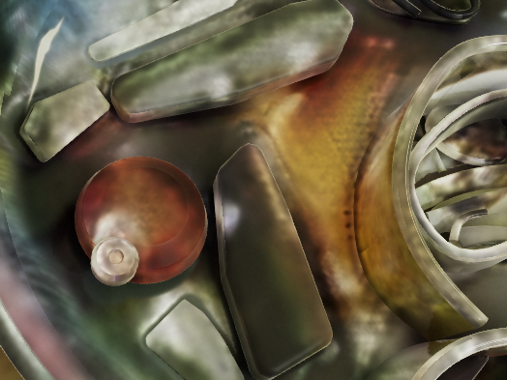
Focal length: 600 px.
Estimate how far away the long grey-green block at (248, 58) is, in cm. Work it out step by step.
Physical size ≈ 10.5 cm
Opposite edges: (114, 106), (353, 21)
Apparent size = √((353 - 114)² + (106 - 21)²) = 254 px
Distance = focal length × physical size / apparent size = 600 × 10.5 / 254 = 24.8 cm
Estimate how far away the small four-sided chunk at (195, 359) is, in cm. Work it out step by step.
Physical size ≈ 2.1 cm
Opposite edges: (180, 375), (220, 334)
Apparent size = √((220 - 180)² + (375 - 334)²) = 57 px
Distance = focal length × physical size / apparent size = 600 × 2.1 / 57 = 22.1 cm
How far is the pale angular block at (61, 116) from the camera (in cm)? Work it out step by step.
Physical size ≈ 1.7 cm
Opposite edges: (46, 97), (77, 135)
Apparent size = √((77 - 46)² + (135 - 97)²) = 49 px
Distance = focal length × physical size / apparent size = 600 × 1.7 / 49 = 20.8 cm
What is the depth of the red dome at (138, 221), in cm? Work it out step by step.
Physical size ≈ 4.4 cm
Opposite edges: (79, 241), (202, 200)
Apparent size = √((202 - 79)² + (241 - 200)²) = 130 px
Distance = focal length × physical size / apparent size = 600 × 4.4 / 130 = 20.3 cm
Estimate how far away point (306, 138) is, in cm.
24.4
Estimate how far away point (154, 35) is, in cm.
24.0
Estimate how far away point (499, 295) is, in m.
0.226
